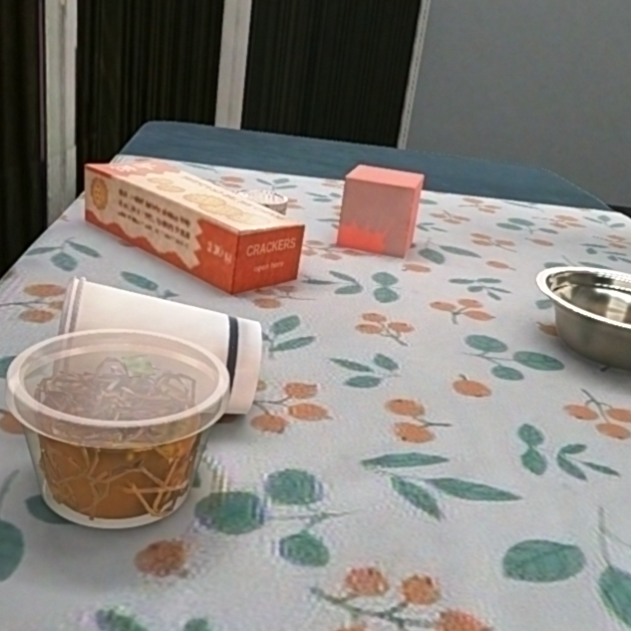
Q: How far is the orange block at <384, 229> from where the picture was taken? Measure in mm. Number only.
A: 750
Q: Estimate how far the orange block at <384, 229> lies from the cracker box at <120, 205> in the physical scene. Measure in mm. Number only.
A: 247
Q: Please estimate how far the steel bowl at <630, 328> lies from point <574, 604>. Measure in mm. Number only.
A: 249
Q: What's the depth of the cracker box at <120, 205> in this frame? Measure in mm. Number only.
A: 692
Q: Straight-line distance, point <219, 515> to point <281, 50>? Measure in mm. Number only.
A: 1606
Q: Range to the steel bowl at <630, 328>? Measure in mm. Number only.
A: 525
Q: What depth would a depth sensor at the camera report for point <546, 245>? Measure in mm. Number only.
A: 877
